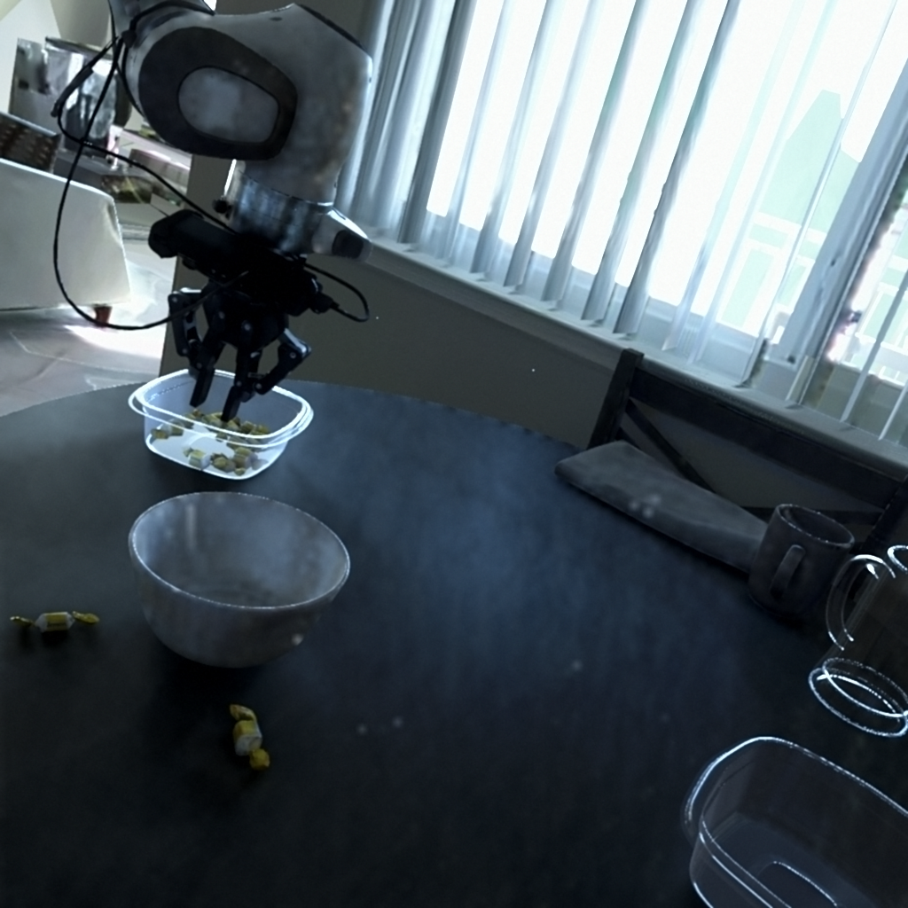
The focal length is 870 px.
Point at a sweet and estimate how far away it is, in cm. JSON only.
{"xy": [242, 743], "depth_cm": 56.1}
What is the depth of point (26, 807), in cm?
48.8
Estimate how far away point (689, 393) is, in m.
1.330
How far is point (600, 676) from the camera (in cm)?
76.9
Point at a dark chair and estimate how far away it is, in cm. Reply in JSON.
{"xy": [729, 428], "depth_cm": 132.6}
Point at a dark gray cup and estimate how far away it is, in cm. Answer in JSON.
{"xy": [793, 559], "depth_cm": 91.4}
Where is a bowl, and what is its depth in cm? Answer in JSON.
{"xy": [203, 569], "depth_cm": 70.8}
